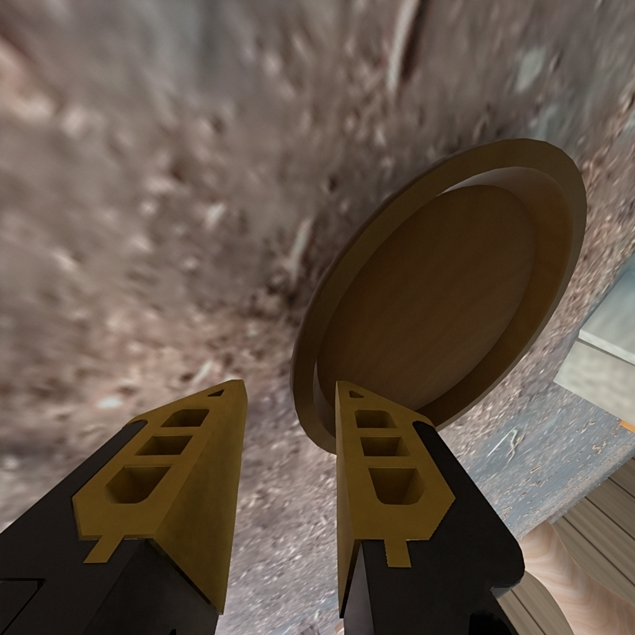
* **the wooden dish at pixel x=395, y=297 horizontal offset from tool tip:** 44 mm right
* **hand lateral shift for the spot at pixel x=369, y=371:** 36 mm right
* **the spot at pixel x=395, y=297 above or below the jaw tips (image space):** above
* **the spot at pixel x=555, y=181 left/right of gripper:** right
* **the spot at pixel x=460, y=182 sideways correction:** 55 mm right
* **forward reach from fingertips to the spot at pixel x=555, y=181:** 41 mm
